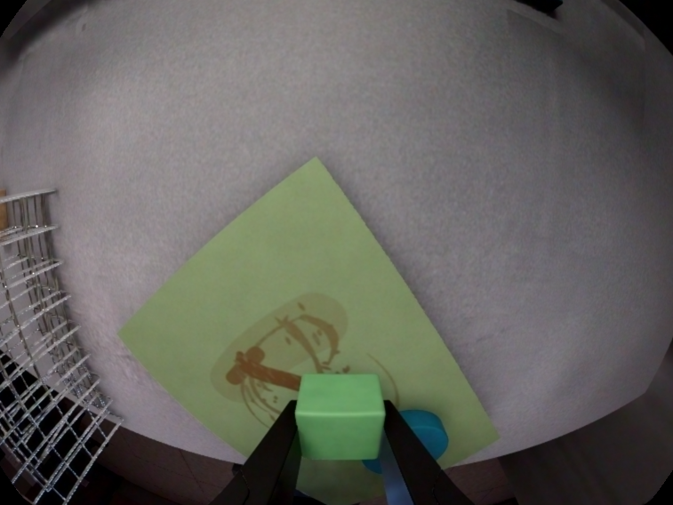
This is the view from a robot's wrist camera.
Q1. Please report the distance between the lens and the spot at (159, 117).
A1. About 12.3 cm.

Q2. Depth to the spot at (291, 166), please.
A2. About 13.1 cm.

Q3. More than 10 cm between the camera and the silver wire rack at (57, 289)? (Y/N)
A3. Y.

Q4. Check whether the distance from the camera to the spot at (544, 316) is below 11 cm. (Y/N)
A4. N.

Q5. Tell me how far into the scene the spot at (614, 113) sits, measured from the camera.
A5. About 11.0 cm.

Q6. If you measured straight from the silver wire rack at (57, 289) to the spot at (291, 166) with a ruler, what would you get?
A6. About 23.6 cm.

